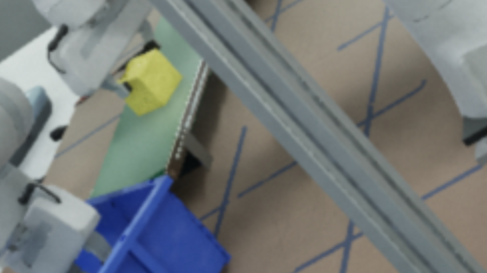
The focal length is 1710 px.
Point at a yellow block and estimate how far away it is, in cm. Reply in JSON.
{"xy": [154, 92], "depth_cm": 241.9}
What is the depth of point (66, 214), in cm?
194.4
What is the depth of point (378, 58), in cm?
225.2
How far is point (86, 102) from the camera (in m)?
2.913
